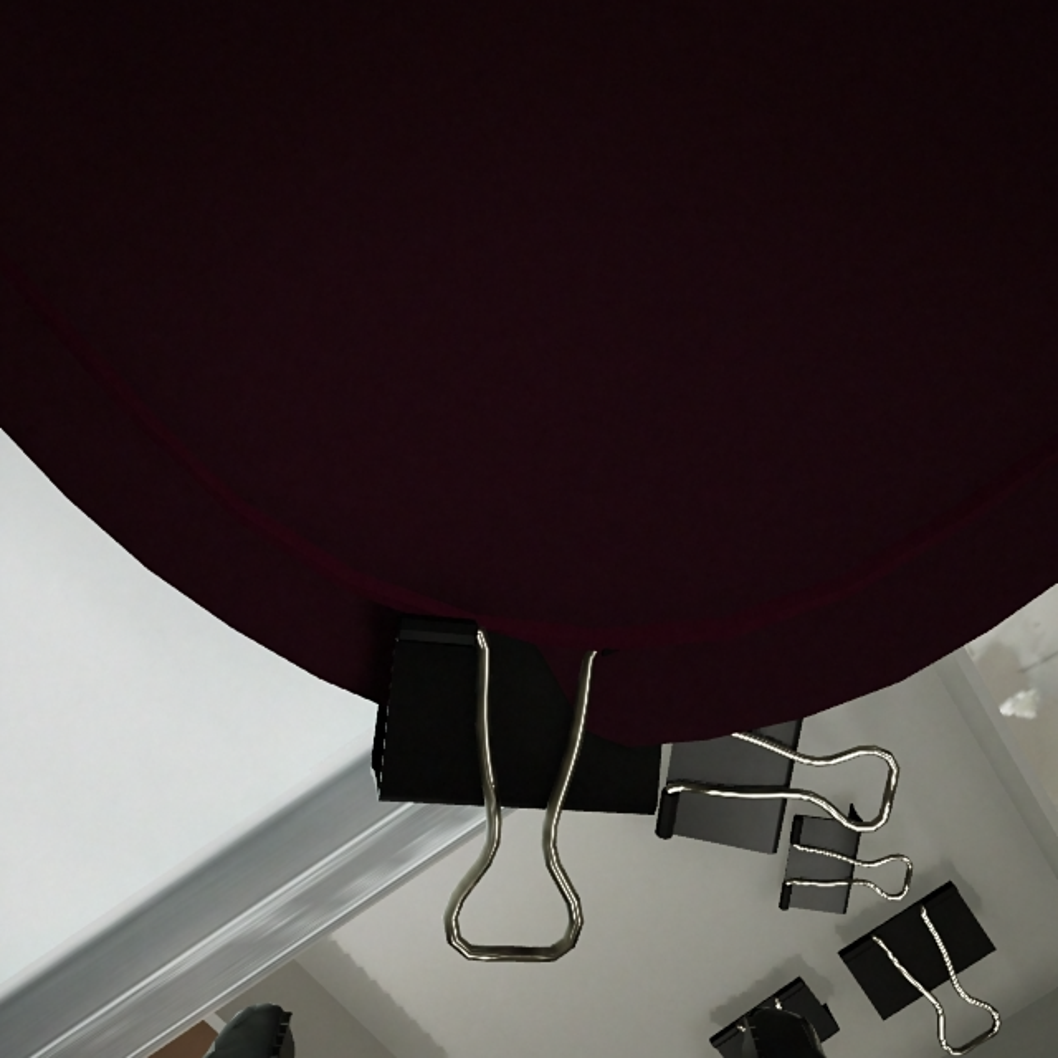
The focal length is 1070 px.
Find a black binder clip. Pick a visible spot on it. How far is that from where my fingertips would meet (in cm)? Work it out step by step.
Where the fingertips would meet: at (518, 1057), depth ≈ 9.4 cm
Black binder clip: at (473, 723), depth ≈ 7.1 cm
Forward = object depth - fingertip depth = 7.1 - 9.4 = -2.3 cm
Right of the fingertips ≈ -0.3 cm
Down from the fingertips ≈ -3.3 cm
Straight-line distance = √(forward² + right² + down²) = √((-2.3)² + (-0.3)² + (-3.3)²) = 4.0 cm
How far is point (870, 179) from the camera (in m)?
0.069
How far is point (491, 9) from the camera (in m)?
0.069
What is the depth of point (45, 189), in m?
0.069
